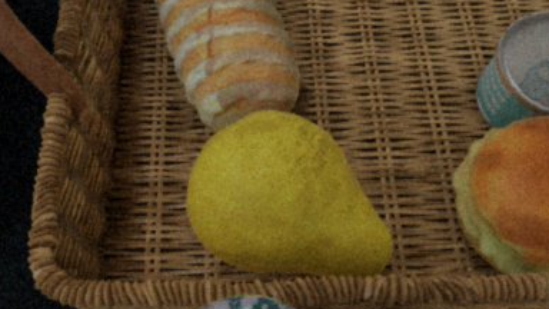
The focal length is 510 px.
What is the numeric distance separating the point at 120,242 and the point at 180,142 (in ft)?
0.192

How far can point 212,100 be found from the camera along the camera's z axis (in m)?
0.228

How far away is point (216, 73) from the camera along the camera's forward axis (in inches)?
8.97

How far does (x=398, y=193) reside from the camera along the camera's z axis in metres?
0.246

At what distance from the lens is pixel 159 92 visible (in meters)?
0.270

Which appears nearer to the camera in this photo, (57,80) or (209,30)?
(57,80)

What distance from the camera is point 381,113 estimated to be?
26.8 cm

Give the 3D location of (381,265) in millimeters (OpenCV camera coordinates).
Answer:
(39, 41, 189)

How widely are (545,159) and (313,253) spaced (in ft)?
0.321

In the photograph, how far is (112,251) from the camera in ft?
0.754

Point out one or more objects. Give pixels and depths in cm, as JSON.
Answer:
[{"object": "golden brown bun", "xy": [546, 172], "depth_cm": 19.9}, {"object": "yellow fruit", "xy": [290, 211], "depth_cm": 17.5}]

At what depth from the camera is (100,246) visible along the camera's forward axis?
9.11 inches

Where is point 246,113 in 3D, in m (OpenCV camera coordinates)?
(-0.013, -0.018, 0.231)

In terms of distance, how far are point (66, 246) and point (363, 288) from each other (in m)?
0.112

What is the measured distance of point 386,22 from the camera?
29.8 centimetres

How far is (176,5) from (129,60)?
1.94 inches

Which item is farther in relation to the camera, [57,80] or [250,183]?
[57,80]

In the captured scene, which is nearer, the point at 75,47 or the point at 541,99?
the point at 75,47
